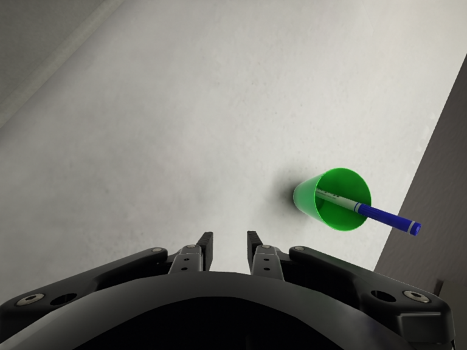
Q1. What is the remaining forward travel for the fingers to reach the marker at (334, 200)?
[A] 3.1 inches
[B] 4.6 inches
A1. [A]

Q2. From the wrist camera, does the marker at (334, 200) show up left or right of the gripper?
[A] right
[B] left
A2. [A]

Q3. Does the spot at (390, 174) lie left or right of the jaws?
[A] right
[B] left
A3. [A]

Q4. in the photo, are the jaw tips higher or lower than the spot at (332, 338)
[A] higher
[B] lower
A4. [A]

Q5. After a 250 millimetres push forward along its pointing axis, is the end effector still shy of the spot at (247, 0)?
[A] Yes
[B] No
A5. [B]

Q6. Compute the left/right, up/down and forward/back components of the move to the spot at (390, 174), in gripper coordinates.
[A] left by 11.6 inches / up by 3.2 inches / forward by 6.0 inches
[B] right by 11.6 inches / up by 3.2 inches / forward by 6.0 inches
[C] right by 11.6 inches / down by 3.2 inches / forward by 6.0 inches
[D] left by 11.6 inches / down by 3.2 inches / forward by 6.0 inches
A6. [B]

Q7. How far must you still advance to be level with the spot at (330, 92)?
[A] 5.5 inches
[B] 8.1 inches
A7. [A]

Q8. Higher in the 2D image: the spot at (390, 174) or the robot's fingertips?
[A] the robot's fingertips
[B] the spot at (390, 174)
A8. [B]

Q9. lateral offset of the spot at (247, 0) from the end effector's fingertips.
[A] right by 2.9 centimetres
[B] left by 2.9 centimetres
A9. [A]

